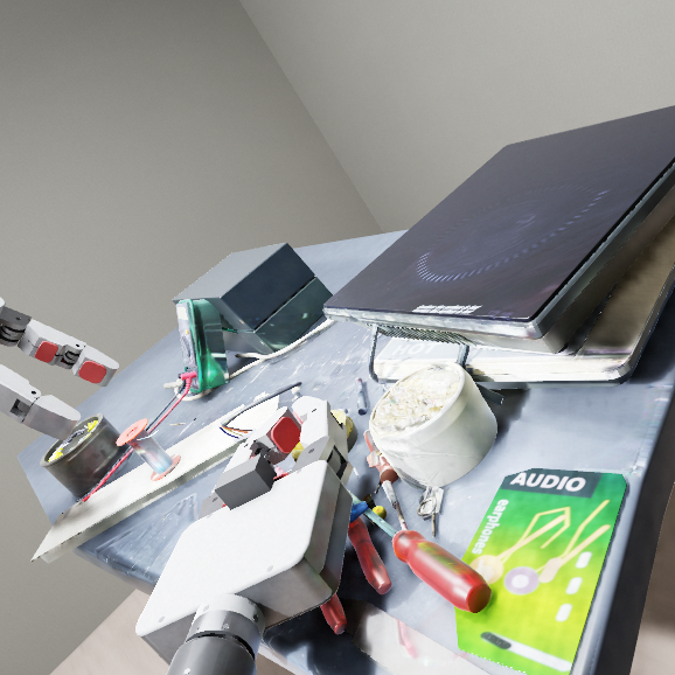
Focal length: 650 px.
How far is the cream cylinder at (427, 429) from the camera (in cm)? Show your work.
Physical size ≈ 9.8 cm
Opposite edges: (385, 458), (481, 394)
Apparent size = √((481 − 385)² + (458 − 394)²) = 115 px
Distance from the camera = focal length × physical size ÷ apparent size = 650 × 9.8 ÷ 115 = 55.4 cm
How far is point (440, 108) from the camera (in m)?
2.195
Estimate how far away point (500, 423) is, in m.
0.576
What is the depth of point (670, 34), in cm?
152.8
